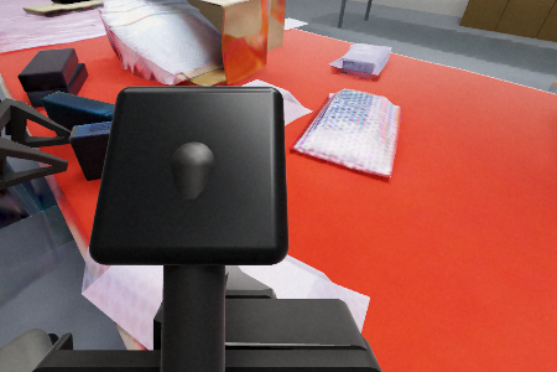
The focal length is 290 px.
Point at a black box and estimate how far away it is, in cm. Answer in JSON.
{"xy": [47, 63], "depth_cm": 57.3}
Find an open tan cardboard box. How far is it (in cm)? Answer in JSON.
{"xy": [251, 17], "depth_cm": 66.7}
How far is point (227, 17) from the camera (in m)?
0.590
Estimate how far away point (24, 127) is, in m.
0.378
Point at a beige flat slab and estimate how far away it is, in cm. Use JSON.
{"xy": [87, 6], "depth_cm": 129.1}
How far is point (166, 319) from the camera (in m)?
0.060
